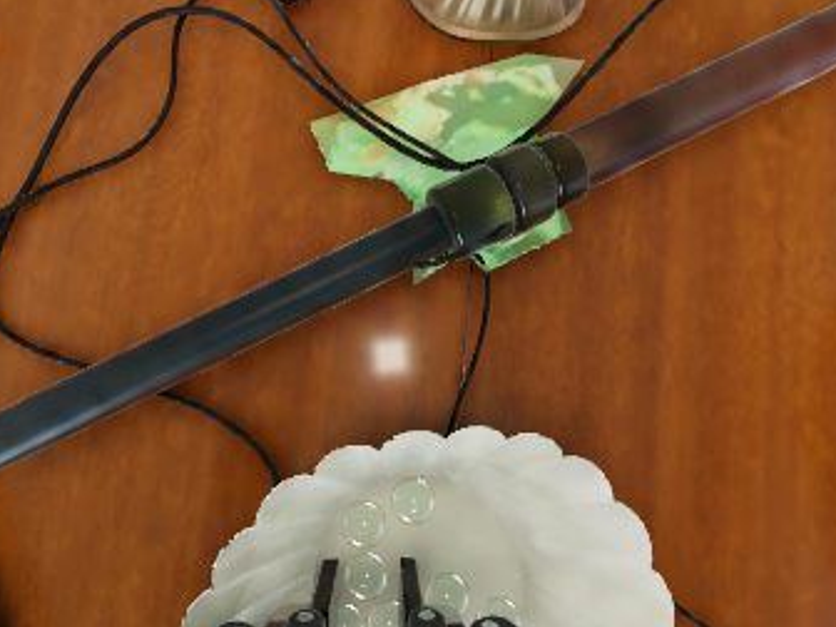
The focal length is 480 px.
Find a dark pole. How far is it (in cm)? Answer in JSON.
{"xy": [777, 63], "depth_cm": 17.0}
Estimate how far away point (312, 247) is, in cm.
20.6
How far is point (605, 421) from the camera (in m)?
0.200
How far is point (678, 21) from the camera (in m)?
0.218
